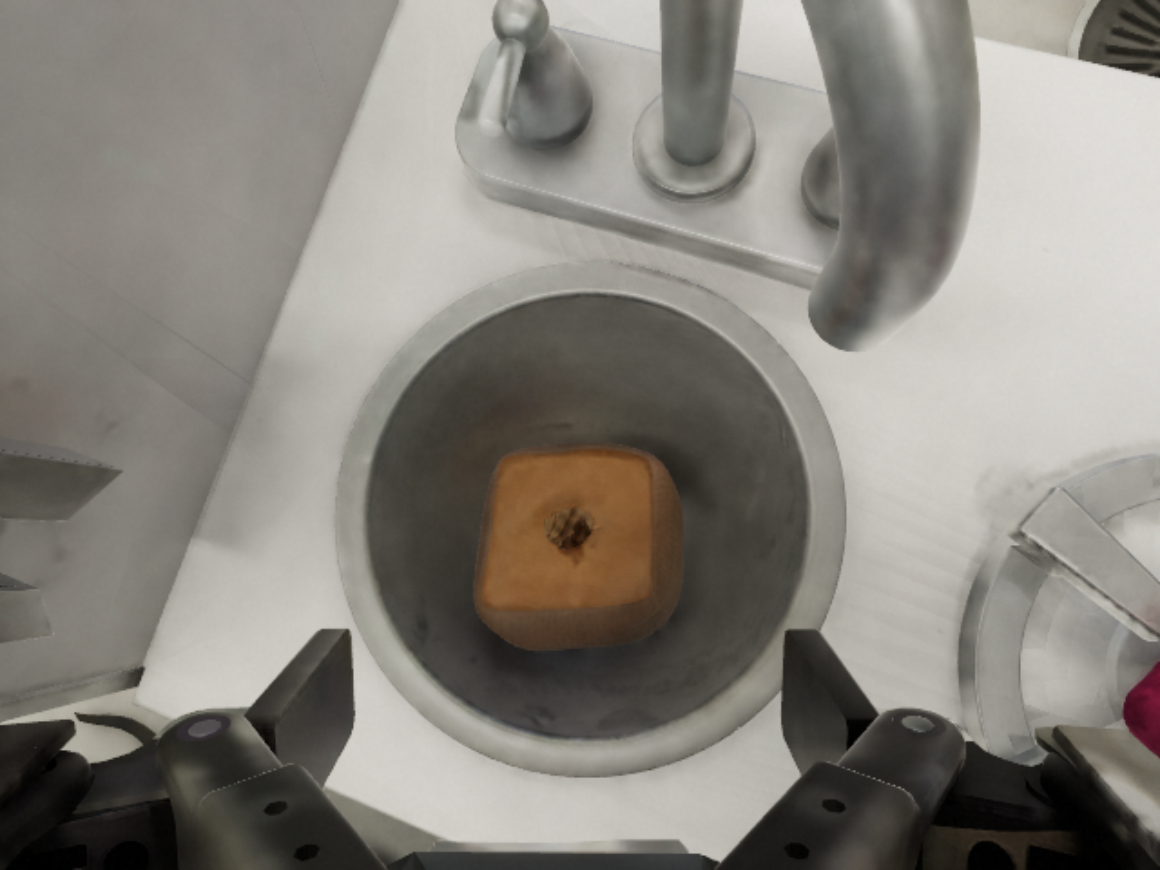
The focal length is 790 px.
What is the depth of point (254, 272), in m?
0.259
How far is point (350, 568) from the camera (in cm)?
26.0
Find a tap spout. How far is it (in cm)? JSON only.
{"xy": [885, 167], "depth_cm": 10.9}
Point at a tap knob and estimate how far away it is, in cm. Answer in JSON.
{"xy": [551, 87], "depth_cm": 23.1}
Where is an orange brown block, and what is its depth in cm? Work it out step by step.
Pixel: (546, 550)
Opposite edges: (578, 442), (578, 648)
Span in pixels = 648 − 442 = 206 px
Actual span ≈ 7.0 cm
Distance from the camera = focal length × actual span ÷ span in pixels = 790 × 7.0 ÷ 206 = 26.8 cm
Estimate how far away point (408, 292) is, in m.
0.274
